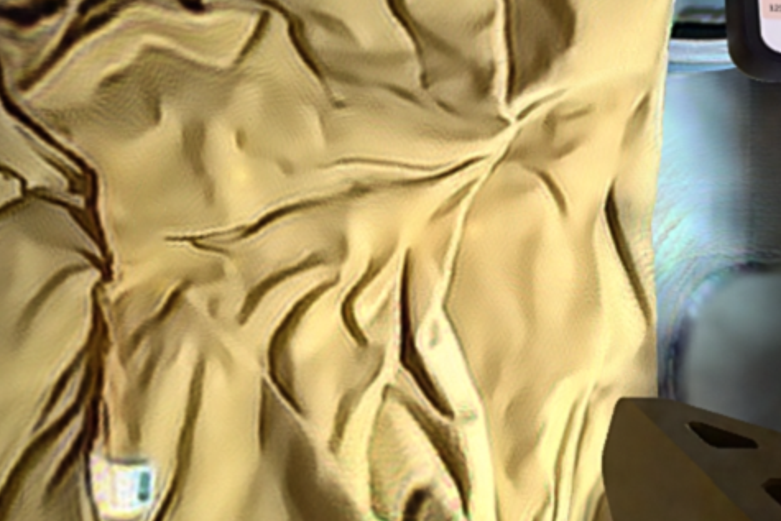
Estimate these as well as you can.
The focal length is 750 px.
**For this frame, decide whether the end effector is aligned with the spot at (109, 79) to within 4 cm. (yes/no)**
no

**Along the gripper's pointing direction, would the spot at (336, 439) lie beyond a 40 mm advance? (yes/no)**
yes

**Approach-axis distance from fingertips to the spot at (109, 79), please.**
Approximately 159 mm.

